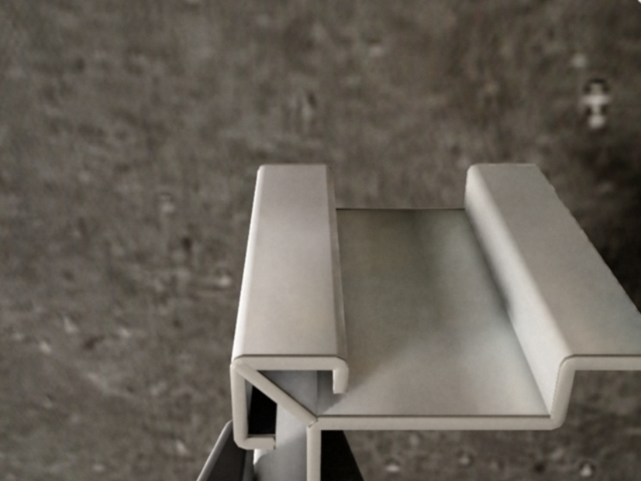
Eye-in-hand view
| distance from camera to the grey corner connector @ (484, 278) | 120 mm |
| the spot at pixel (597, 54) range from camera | 197 mm |
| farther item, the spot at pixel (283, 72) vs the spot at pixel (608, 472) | the spot at pixel (608, 472) |
